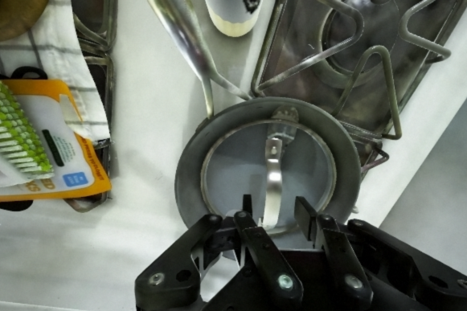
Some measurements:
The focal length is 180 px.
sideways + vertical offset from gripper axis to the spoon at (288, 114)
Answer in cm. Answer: 2.1 to the right, 8.5 up
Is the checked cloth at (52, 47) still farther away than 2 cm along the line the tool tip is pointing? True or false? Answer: True
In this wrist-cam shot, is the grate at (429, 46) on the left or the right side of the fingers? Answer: right
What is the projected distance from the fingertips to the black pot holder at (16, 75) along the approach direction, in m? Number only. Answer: 0.037
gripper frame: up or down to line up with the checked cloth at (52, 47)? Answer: up
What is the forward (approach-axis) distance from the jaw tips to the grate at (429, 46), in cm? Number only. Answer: 5.7
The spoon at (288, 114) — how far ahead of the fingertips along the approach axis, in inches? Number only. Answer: 1.4
